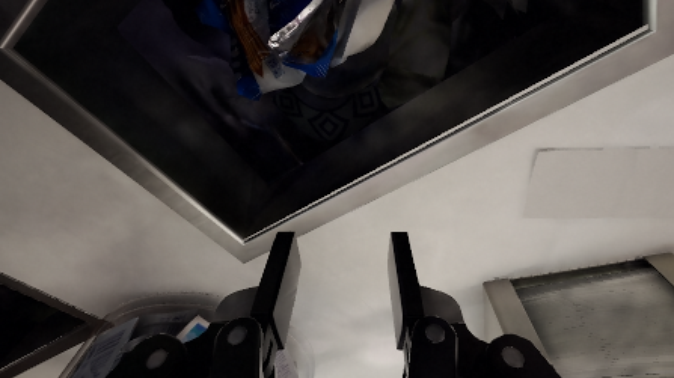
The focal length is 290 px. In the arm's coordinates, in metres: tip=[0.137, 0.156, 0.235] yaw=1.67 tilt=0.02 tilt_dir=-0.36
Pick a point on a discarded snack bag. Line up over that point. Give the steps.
Discarded snack bag: at (303, 23)
Going straight down, the gripper lands at: (354, 70)
Offset right in the image ≈ -0.044 m
Offset up in the image ≈ 0.056 m
Image right, in the arm's axes = (cos(yaw), sin(yaw)) = (cos(1.67), sin(1.67)) = (-0.099, 0.995)
Image up, in the arm's axes = (-sin(yaw), cos(yaw)) = (-0.995, -0.099)
Move = offset right · image right + offset up · image up = -0.044 · (-0.099, 0.995) + 0.056 · (-0.995, -0.099) = (-0.051, -0.049) m
Goal = tip + move = (0.137, 0.156) + (-0.051, -0.049) = (0.086, 0.107) m
Distance to move = √((-0.051)² + (-0.049)²) = 0.071 m
Lined up before moving (within 0.02 m)? 0.071 ≥ 0.02, so no
